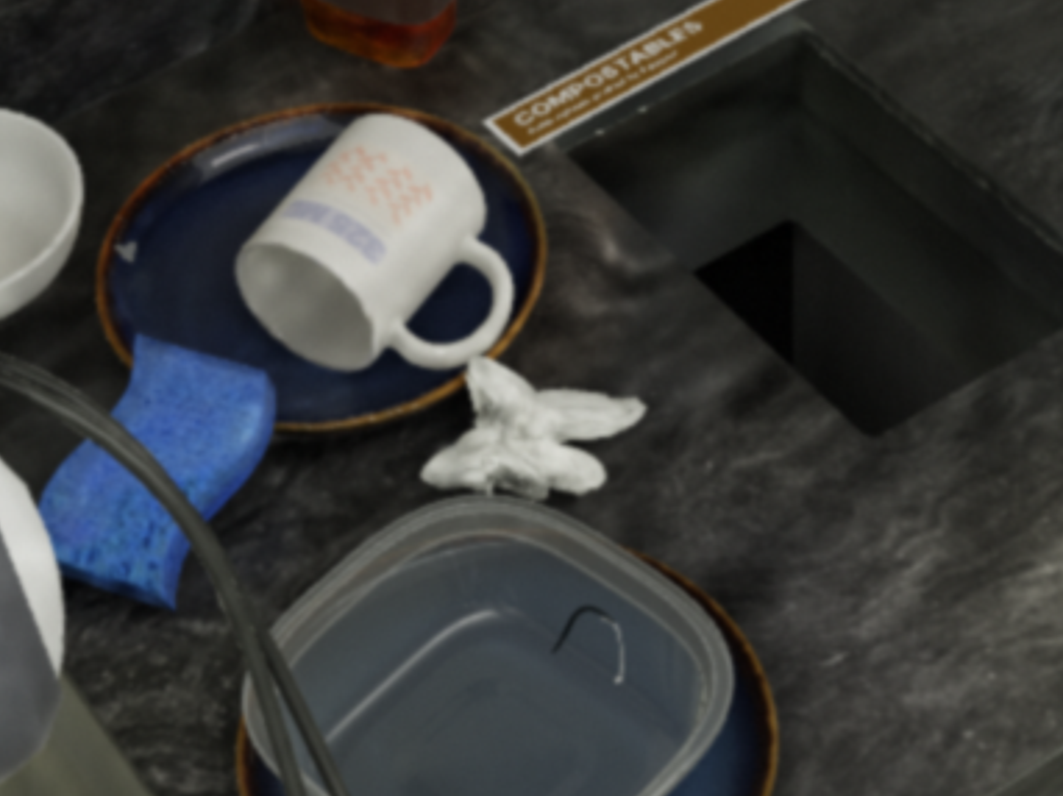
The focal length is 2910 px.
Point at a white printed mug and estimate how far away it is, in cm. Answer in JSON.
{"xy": [368, 210], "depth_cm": 133.3}
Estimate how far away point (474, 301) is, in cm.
139.3
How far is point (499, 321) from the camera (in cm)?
134.8
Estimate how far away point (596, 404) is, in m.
1.33
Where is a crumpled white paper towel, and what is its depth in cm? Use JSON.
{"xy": [505, 421], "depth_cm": 130.7}
